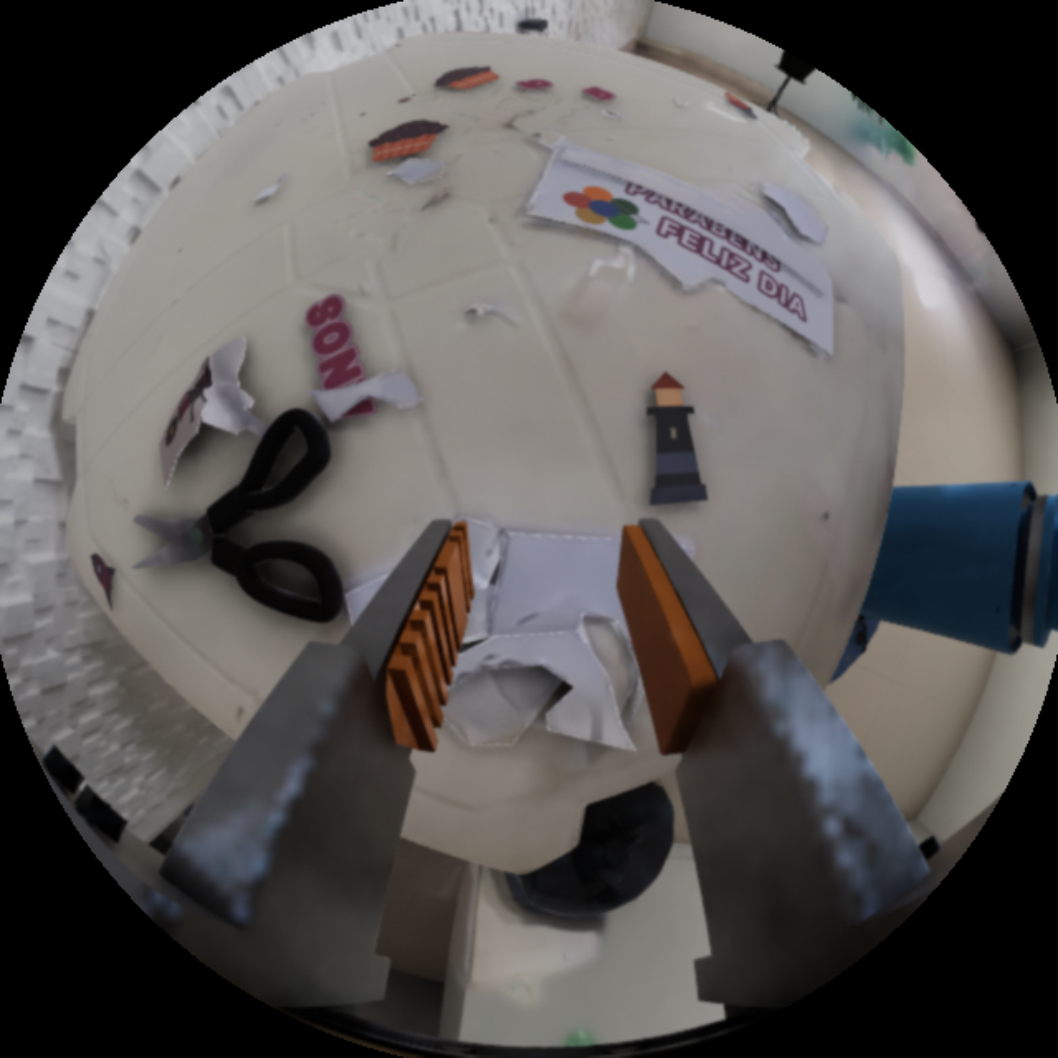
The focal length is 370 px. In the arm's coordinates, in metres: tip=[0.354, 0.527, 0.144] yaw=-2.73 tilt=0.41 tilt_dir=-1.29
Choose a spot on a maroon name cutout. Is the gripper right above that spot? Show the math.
Maroon name cutout: at (334, 362)
Going straight down, the gripper lands at: (534, 539)
Offset right in the image: about -0.081 m
Offset up in the image: about 0.074 m
Image right, in the arm's axes = (cos(yaw), sin(yaw)) = (cos(-2.73), sin(-2.73)) = (-0.916, -0.400)
Image up, in the arm's axes = (-sin(yaw), cos(yaw)) = (0.400, -0.916)
Move = offset right * image right + offset up * image up = -0.081 * (-0.916, -0.400) + 0.074 * (0.400, -0.916) = (0.104, -0.035) m
Goal = tip + move = (0.354, 0.527) + (0.104, -0.035) = (0.458, 0.492) m
Distance to move = sqrt(0.104^2 + (-0.035)^2) = 0.110 m
Lined up (within 0.02 m)? 0.110 >= 0.02, so no
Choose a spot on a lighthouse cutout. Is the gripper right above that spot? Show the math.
Lighthouse cutout: at (673, 488)
Going straight down, the gripper lands at: (534, 539)
Offset right in the image: about 0.054 m
Offset up in the image: about 0.018 m
Image right, in the arm's axes = (cos(yaw), sin(yaw)) = (cos(-2.73), sin(-2.73)) = (-0.916, -0.400)
Image up, in the arm's axes = (-sin(yaw), cos(yaw)) = (0.400, -0.916)
Move = offset right * image right + offset up * image up = 0.054 * (-0.916, -0.400) + 0.018 * (0.400, -0.916) = (-0.042, -0.038) m
Goal = tip + move = (0.354, 0.527) + (-0.042, -0.038) = (0.312, 0.489) m
Distance to move = sqrt((-0.042)^2 + (-0.038)^2) = 0.057 m
Lined up (within 0.02 m)? 0.057 >= 0.02, so no
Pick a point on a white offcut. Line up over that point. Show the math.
White offcut: at (800, 210)
Going straight down, the gripper lands at: (534, 539)
Offset right in the image: about 0.177 m
Offset up in the image: about 0.209 m
Image right, in the arm's axes = (cos(yaw), sin(yaw)) = (cos(-2.73), sin(-2.73)) = (-0.916, -0.400)
Image up, in the arm's axes = (-sin(yaw), cos(yaw)) = (0.400, -0.916)
Move = offset right * image right + offset up * image up = 0.177 * (-0.916, -0.400) + 0.209 * (0.400, -0.916) = (-0.079, -0.262) m
Goal = tip + move = (0.354, 0.527) + (-0.079, -0.262) = (0.275, 0.265) m
Distance to move = sqrt((-0.079)^2 + (-0.262)^2) = 0.274 m
Lined up before moving (within 0.02 m)? 0.274 >= 0.02, so no
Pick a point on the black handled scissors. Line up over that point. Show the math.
Black handled scissors: at (238, 557)
Going straight down, the gripper lands at: (534, 539)
Offset right in the image: about -0.122 m
Offset up in the image: about -0.007 m
Image right, in the arm's axes = (cos(yaw), sin(yaw)) = (cos(-2.73), sin(-2.73)) = (-0.916, -0.400)
Image up, in the arm's axes = (-sin(yaw), cos(yaw)) = (0.400, -0.916)
Move = offset right * image right + offset up * image up = -0.122 * (-0.916, -0.400) + (-0.007) * (0.400, -0.916) = (0.109, 0.055) m
Goal = tip + move = (0.354, 0.527) + (0.109, 0.055) = (0.463, 0.582) m
Distance to move = sqrt(0.109^2 + 0.055^2) = 0.122 m
Lined up before moving (within 0.02 m)? 0.122 >= 0.02, so no
